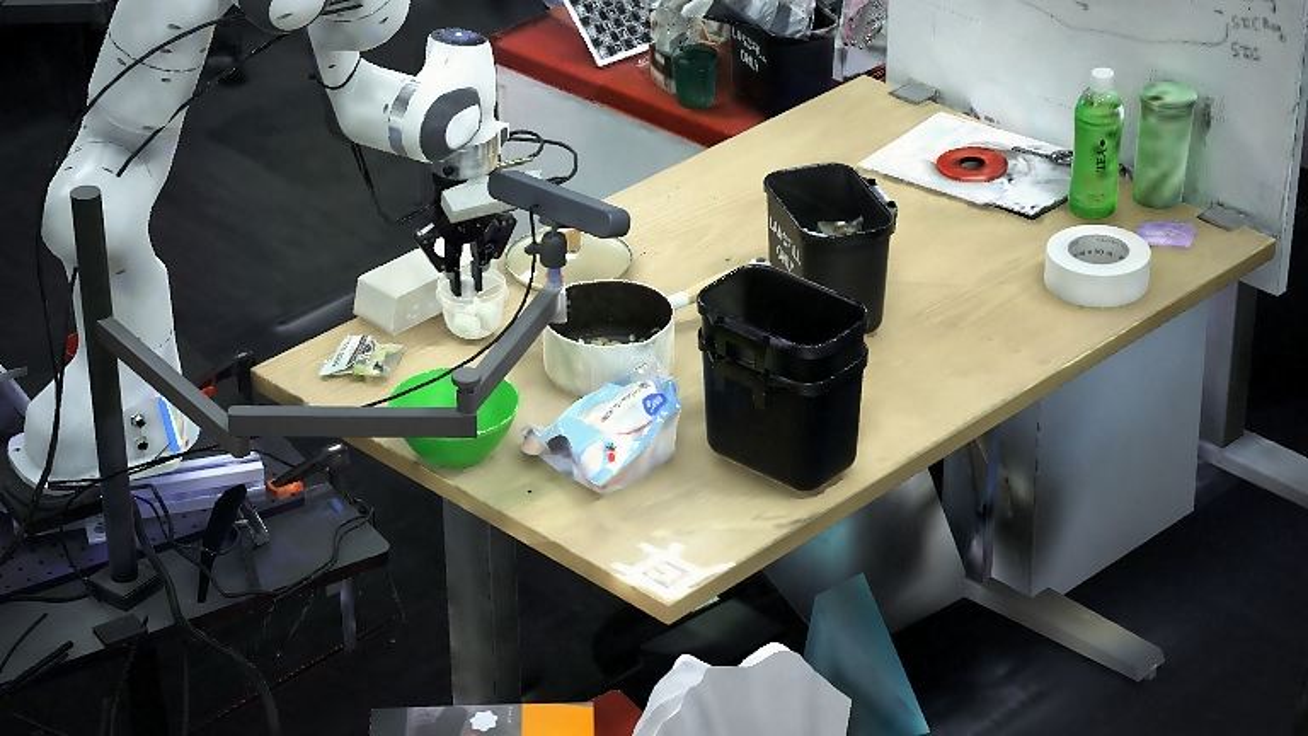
the stacked bin at 831,324 span across:
0.20 meters
the white tape roll at 1085,280 width (real):
0.13 meters
point-to-point distance the blue marshmallow bag at 613,418–the dark green cup at 700,91:
1.33 meters
Euclidean the green bottle at 1097,147–the stacked black bins at 763,437:
0.79 meters
the stacked bin at 831,324 / the white tape roll at 1085,280 distance:
0.50 meters
